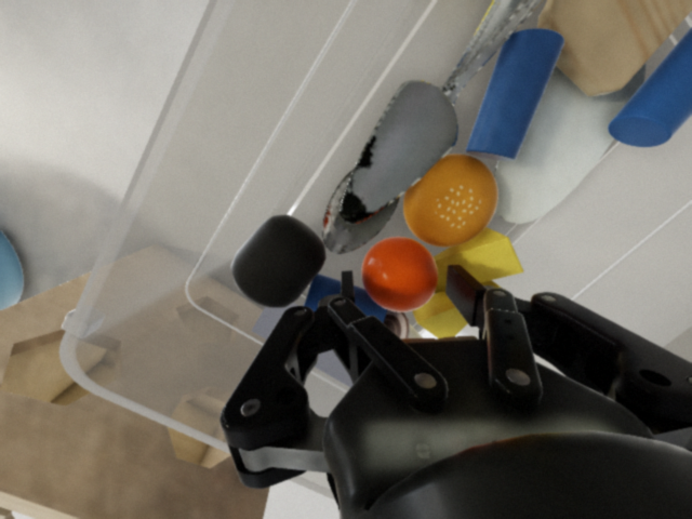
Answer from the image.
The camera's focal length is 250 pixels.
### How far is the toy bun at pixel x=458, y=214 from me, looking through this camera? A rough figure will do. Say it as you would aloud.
Sixteen centimetres.

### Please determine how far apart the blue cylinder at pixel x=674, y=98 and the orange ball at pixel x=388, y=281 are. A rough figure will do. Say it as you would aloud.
Eighteen centimetres.

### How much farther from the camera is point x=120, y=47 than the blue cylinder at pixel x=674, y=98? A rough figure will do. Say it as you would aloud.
Two centimetres.

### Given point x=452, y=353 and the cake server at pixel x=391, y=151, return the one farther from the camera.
The cake server at pixel x=391, y=151.

